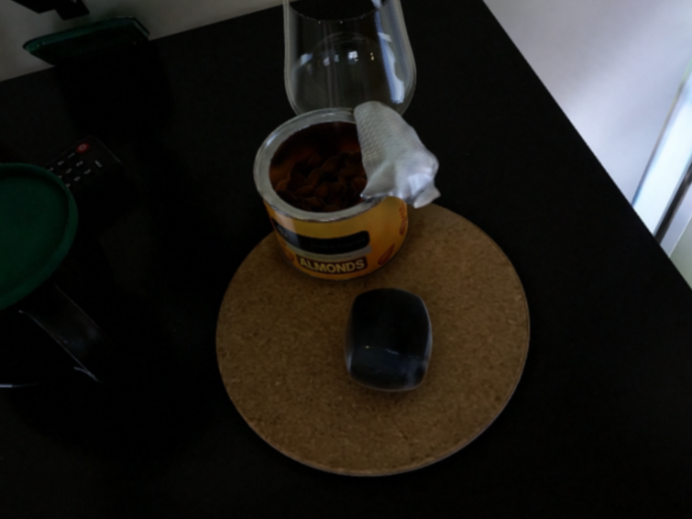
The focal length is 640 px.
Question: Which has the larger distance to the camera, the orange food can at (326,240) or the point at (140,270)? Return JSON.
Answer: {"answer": "point at (140,270)"}

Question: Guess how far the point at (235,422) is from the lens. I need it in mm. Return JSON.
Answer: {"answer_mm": 361}

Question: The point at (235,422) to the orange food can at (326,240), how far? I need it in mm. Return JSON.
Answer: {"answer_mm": 114}

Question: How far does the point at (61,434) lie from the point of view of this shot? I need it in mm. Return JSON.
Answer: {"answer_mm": 368}

